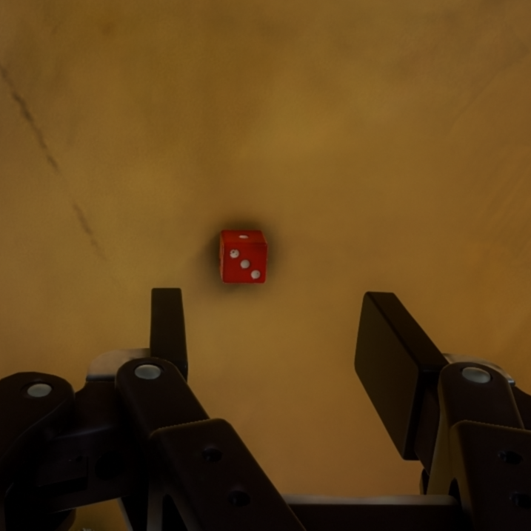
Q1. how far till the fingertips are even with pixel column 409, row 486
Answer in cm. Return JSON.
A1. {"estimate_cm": 7.4}

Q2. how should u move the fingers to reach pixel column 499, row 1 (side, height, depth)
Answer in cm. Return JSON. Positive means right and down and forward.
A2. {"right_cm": 7.9, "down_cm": -7.4, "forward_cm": 7.2}

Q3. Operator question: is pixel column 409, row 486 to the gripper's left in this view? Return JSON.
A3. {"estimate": false}

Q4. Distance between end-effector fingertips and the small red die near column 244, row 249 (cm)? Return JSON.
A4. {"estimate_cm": 5.8}

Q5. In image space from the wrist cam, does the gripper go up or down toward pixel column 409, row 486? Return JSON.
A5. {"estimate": "down"}

